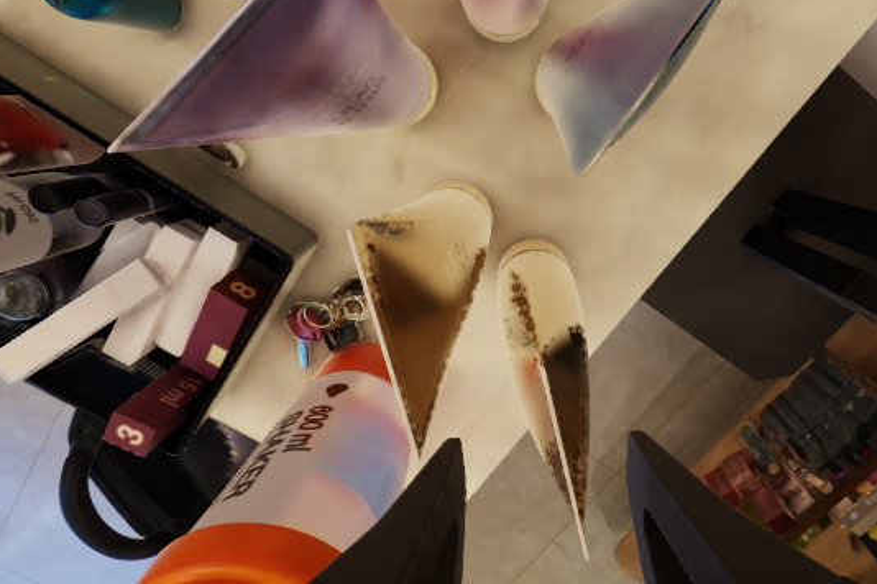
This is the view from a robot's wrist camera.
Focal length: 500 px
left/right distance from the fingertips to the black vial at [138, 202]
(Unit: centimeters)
left by 21.4

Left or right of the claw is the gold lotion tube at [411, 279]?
left

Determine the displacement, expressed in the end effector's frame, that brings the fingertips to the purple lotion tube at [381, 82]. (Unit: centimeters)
left by 5.5 / up by 6.8 / forward by 12.0

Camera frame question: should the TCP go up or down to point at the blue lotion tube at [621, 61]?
up

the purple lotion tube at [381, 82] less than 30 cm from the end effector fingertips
Yep

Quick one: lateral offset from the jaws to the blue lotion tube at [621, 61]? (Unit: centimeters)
right by 2.3

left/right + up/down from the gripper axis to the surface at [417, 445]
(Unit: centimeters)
left by 3.5 / down by 2.9

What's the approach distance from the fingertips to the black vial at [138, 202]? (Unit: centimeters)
19.0

